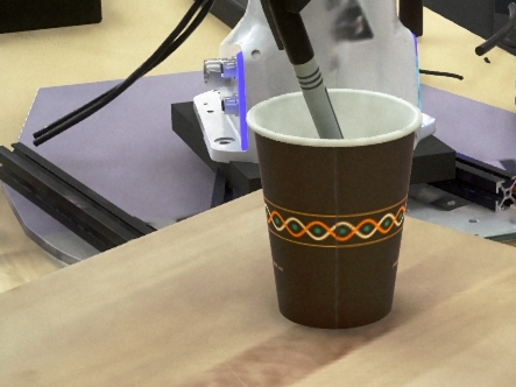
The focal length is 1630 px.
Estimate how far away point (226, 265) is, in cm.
92.0
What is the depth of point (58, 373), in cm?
79.3
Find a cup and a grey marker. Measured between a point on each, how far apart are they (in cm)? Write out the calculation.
Cup: at (318, 241), depth ≈ 81.7 cm
Grey marker: at (332, 127), depth ≈ 82.0 cm
Gap in the image plane ≈ 5.8 cm
Depth gap = 82.0 - 81.7 = 0.3 cm
Total distance = sqrt(gap in the image plane^2 + depth gap^2) = sqrt(5.8^2 + 0.3^2) = 5.8 cm
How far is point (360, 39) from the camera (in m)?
1.206
